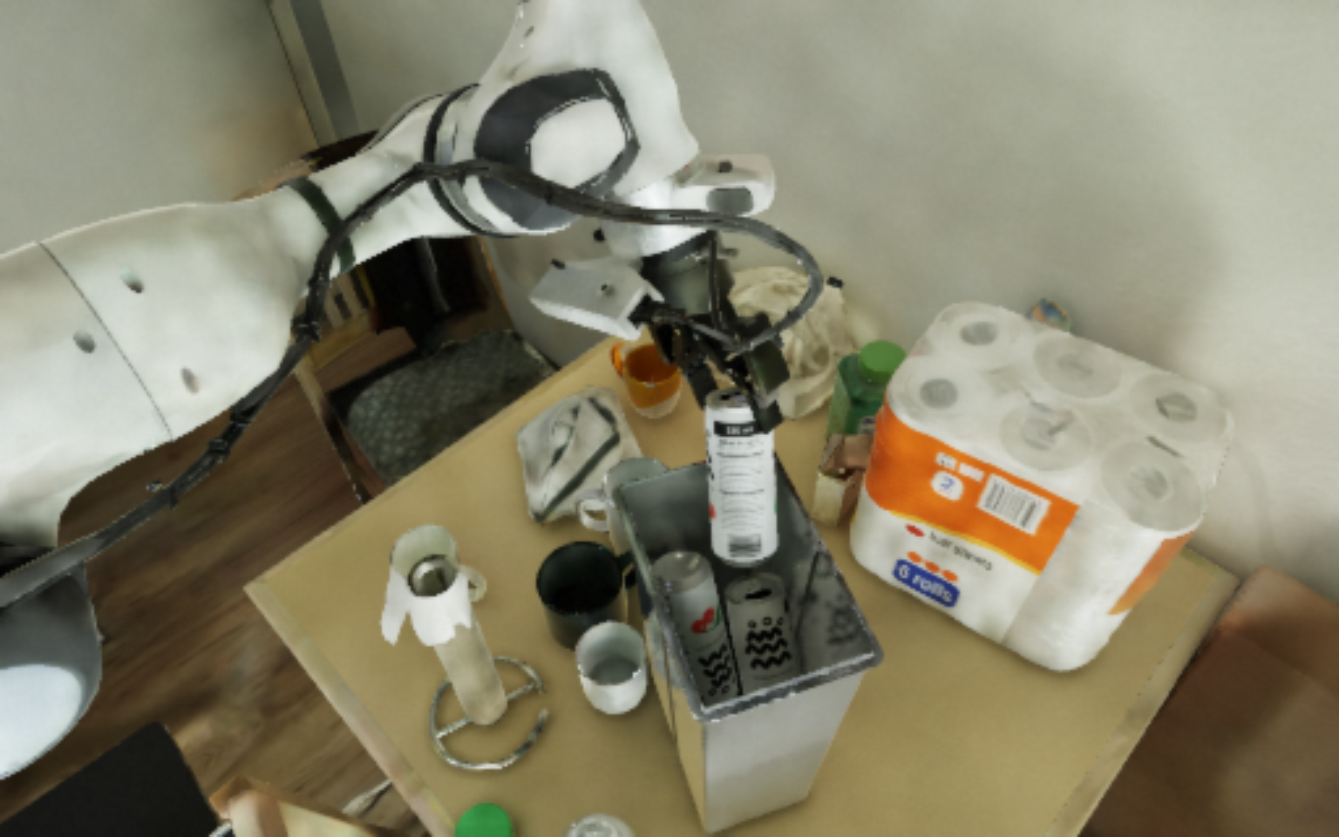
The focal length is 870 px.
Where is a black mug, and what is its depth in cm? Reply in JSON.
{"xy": [566, 592], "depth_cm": 108.6}
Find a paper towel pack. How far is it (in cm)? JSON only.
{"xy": [1044, 534], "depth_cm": 87.3}
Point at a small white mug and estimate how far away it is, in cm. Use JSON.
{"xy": [615, 668], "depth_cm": 101.9}
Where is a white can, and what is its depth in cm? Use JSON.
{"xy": [733, 503], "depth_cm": 73.0}
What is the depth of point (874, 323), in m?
1.34
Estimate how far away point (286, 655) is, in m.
1.88
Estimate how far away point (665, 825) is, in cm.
90.8
